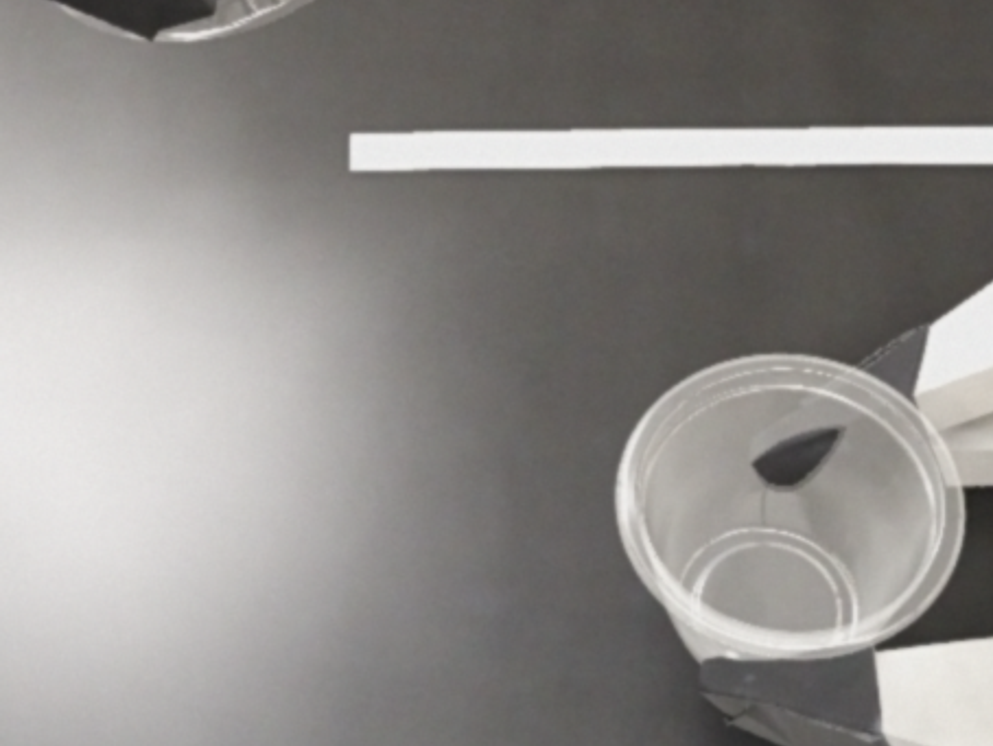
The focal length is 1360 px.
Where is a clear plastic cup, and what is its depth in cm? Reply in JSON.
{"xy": [690, 541], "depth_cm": 20.3}
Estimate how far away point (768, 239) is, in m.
0.240
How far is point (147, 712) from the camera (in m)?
0.199
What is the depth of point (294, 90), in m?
0.266
